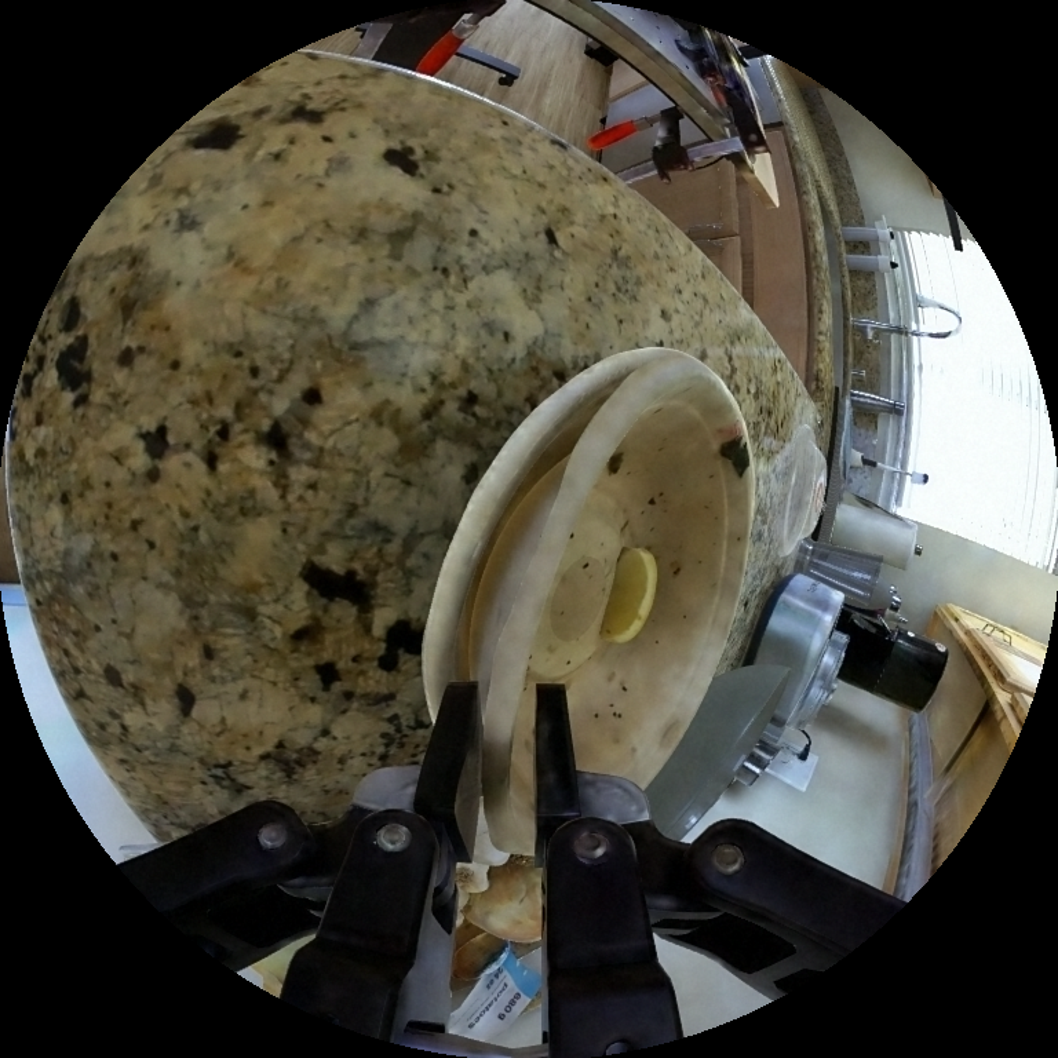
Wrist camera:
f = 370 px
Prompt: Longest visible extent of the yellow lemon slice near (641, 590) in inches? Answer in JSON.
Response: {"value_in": 2.1}

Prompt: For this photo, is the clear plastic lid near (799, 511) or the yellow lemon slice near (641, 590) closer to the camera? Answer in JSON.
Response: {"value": "yellow lemon slice"}

